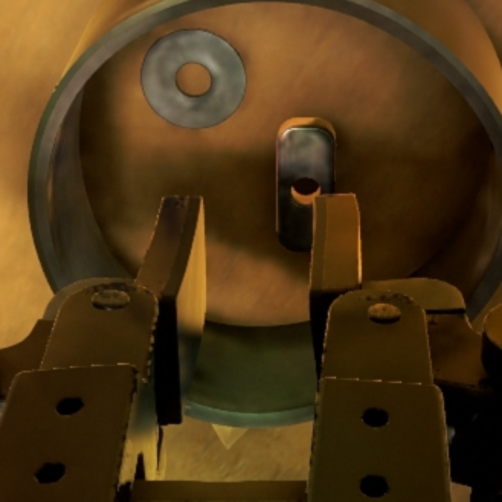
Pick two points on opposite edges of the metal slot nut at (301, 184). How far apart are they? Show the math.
Actual span ≈ 1.1 cm
Edge pixels: (276, 184), (333, 184)
Span in the image = 333 - 276 = 57 px
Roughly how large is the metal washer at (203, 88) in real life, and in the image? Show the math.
Actual span ≈ 1.9 cm
Edge pixels: (156, 41), (230, 115)
Span in the image = sqrt((230 - 156)^2 + (115 - 41)^2) = 105 px
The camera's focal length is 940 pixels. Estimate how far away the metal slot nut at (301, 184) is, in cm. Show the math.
Distance = focal length * actual span / span in the image = 940 * 1.1 / 57 = 18.1 cm
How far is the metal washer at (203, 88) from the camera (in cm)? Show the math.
Distance = focal length * actual span / span in the image = 940 * 1.9 / 105 = 17.0 cm
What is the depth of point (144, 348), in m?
0.106
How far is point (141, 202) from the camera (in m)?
0.184
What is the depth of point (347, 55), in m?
0.171
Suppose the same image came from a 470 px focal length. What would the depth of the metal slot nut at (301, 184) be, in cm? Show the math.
Distance = focal length * actual span / span in the image = 470 * 1.1 / 57 = 9.1 cm
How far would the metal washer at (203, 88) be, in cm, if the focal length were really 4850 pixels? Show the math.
Distance = focal length * actual span / span in the image = 4850 * 1.9 / 105 = 87.8 cm
